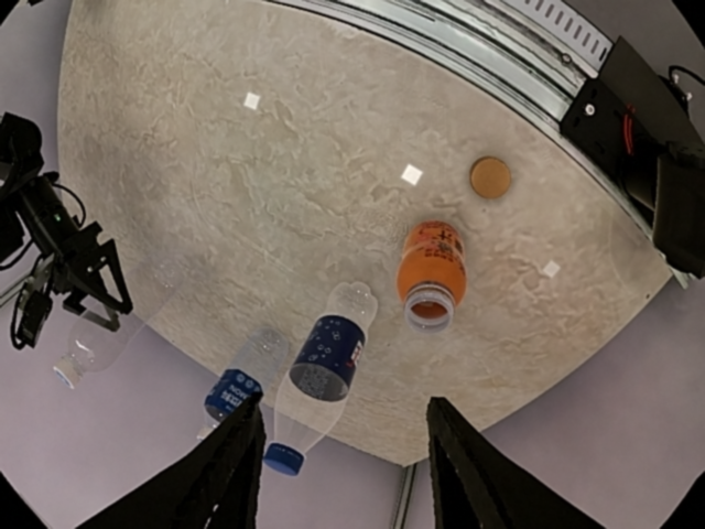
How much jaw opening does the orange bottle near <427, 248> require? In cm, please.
5.8 centimeters
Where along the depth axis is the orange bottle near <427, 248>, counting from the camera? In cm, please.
23.8 centimeters
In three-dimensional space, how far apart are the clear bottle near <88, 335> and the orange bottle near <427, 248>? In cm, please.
32.8 centimeters
